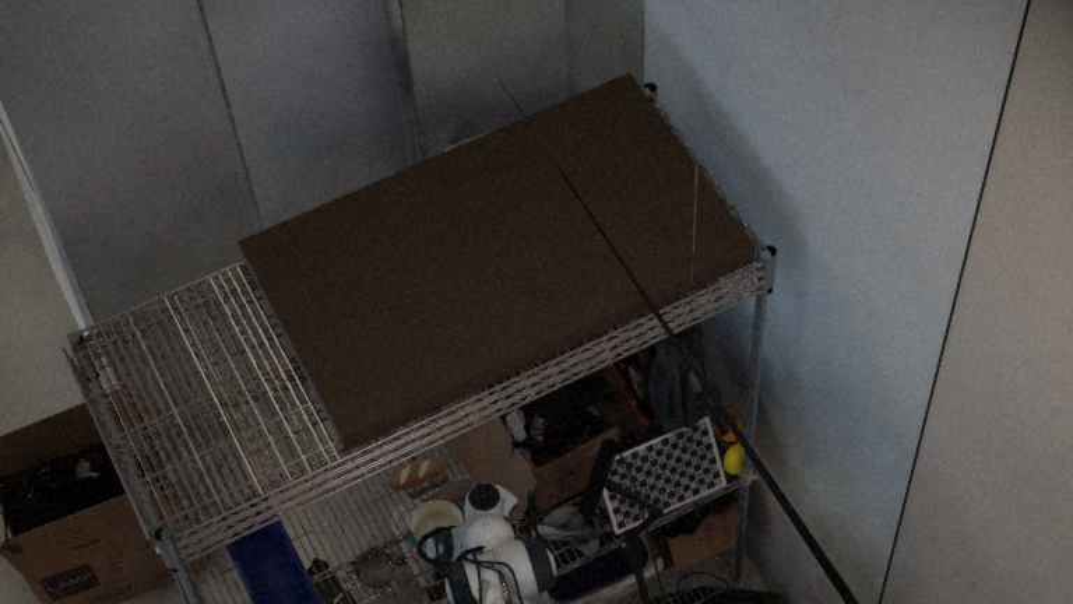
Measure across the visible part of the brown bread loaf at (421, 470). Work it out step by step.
Actual size ≈ 13.8 cm
Edges: (389, 486), (441, 461)
Apparent size = √((441 - 389)² + (486 - 461)²) = 58 px
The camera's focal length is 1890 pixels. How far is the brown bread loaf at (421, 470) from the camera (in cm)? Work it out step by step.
Distance from the camera = focal length · actual size / apparent size = 1890 · 13.8 / 58 = 449.7 cm
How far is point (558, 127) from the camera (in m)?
3.965
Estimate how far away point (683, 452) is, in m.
4.484
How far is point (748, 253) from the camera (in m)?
3.787
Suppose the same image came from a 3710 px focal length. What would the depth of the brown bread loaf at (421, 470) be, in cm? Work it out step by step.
Distance from the camera = focal length · actual size / apparent size = 3710 · 13.8 / 58 = 882.7 cm
